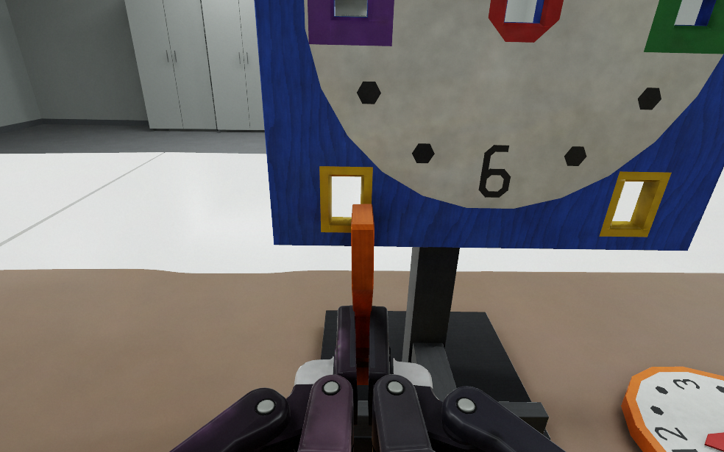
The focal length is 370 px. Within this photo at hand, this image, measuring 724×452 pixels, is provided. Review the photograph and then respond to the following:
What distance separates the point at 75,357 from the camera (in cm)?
30.8

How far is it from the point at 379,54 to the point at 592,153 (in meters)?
0.082

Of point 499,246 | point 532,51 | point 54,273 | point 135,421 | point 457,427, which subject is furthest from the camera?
point 54,273

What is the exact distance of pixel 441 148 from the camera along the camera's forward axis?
130mm

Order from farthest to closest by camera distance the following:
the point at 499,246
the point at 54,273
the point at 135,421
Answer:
the point at 54,273 → the point at 135,421 → the point at 499,246

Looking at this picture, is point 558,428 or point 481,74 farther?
point 558,428

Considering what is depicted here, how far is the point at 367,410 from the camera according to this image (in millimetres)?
201

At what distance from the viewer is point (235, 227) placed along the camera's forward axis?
0.550 metres

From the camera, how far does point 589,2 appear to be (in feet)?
0.369

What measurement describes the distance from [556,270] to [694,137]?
1.219 feet

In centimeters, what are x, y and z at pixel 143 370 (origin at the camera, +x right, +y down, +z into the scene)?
(-17.5, 11.6, 29.8)

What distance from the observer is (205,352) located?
1.044 feet

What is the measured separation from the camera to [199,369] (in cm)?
30.1

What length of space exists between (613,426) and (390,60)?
0.975ft

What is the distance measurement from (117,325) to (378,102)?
1.147 ft

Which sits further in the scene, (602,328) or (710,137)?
(602,328)

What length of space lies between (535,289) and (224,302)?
339 mm

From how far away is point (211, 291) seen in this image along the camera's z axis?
0.397m

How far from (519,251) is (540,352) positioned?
7.99 inches

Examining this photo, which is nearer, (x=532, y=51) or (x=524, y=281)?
(x=532, y=51)

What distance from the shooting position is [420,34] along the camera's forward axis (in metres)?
0.115

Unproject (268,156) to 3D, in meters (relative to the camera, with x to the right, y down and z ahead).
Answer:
(-0.033, -0.025, 0.130)

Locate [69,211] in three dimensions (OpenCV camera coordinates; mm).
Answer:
(-464, -23, 584)
